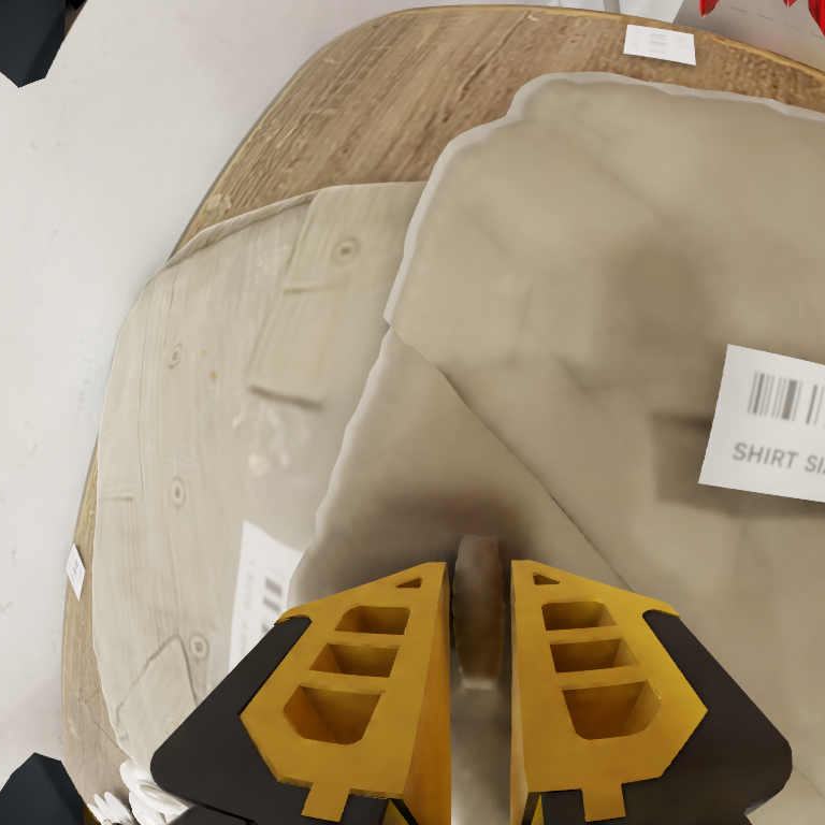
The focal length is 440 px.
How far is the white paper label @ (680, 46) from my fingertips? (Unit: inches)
10.6 inches
